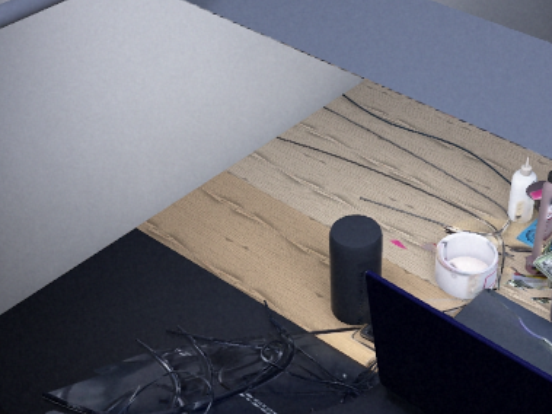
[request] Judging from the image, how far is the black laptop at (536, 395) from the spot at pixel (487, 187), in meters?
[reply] 0.69 m.
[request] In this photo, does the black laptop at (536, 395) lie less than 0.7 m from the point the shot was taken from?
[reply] No.
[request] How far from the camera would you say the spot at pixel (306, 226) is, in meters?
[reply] 1.53 m.
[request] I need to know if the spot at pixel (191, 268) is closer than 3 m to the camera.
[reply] Yes.
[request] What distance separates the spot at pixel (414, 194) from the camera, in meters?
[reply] 1.58 m.
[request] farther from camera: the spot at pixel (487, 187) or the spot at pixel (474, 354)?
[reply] The spot at pixel (487, 187).
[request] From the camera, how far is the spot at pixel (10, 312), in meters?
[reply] 1.41 m.
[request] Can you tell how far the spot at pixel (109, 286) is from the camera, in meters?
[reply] 1.45 m.
